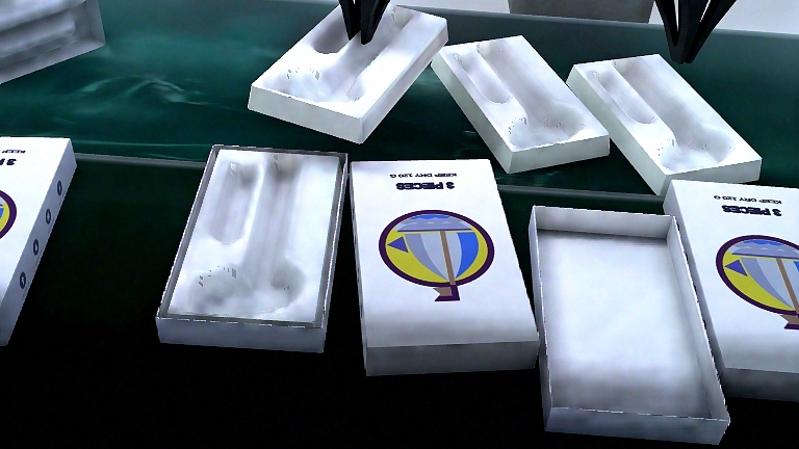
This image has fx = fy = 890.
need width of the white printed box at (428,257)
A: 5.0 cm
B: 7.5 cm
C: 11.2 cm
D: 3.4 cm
C
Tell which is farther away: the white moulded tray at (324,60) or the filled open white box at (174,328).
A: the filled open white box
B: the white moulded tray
B
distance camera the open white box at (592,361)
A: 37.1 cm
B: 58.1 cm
B
